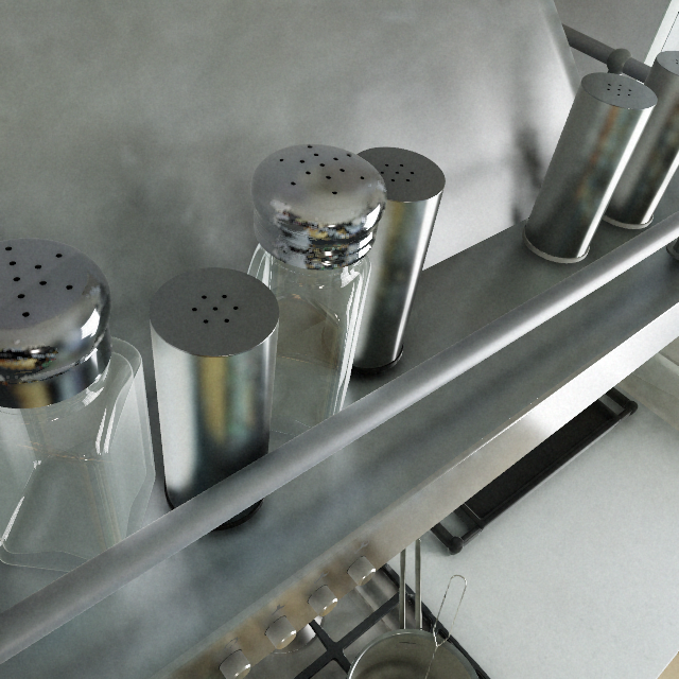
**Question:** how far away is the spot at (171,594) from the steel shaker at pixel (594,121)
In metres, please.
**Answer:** 0.239

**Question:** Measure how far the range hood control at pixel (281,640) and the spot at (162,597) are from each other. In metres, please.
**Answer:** 0.041

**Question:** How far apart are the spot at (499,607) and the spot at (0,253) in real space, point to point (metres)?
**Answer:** 1.047

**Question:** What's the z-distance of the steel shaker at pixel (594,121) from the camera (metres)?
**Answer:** 0.288

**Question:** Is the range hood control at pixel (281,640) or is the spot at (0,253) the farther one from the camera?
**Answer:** range hood control at pixel (281,640)

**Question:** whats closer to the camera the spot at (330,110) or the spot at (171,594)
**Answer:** spot at (171,594)

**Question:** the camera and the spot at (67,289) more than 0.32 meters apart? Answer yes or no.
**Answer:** No

